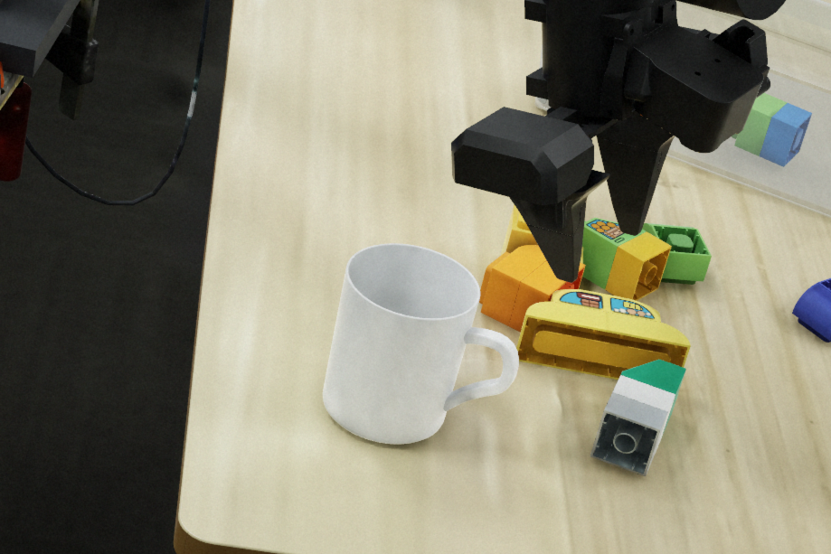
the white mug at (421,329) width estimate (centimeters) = 10
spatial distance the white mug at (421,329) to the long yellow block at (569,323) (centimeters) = 15
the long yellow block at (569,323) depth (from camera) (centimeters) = 123
